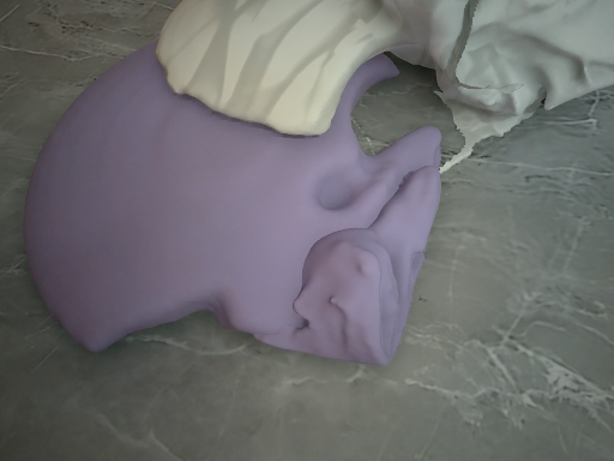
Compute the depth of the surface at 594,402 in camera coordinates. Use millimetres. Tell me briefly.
Roughly 251 millimetres from the viewpoint.
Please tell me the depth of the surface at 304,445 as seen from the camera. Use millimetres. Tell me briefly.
It's about 256 millimetres away.
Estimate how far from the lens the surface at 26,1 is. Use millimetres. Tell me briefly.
That's 424 millimetres.
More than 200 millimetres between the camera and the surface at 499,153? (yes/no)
yes
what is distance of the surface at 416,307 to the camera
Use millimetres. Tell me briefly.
The depth is 281 millimetres.
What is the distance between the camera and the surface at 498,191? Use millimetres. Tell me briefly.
The depth is 306 millimetres.
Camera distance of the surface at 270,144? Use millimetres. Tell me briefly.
287 millimetres, roughly.
